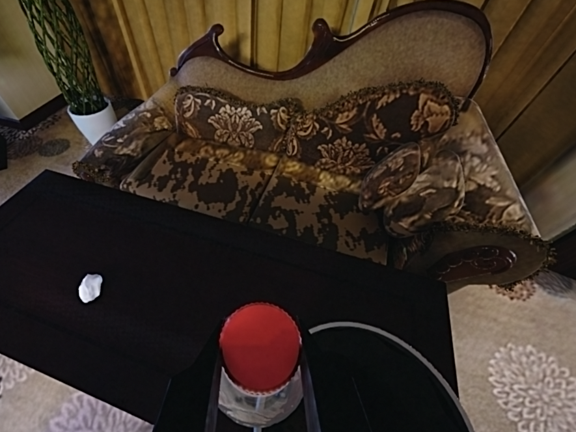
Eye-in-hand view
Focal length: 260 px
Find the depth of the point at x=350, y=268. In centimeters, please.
approx. 66.0 cm
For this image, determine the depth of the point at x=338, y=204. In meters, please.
approx. 1.346 m
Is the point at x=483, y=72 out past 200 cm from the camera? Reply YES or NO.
NO
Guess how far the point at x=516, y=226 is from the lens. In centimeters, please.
approx. 93.6 cm
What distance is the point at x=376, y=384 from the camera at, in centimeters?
approx. 43.2 cm
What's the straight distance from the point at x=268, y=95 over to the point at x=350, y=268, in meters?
approx. 1.284 m
